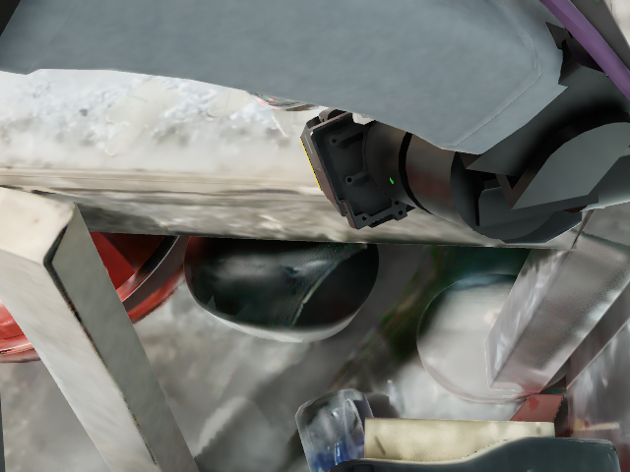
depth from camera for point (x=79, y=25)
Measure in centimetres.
about 19.4 centimeters
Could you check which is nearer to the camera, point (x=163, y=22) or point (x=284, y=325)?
point (x=163, y=22)
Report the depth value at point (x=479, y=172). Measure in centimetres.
about 36.2 centimeters
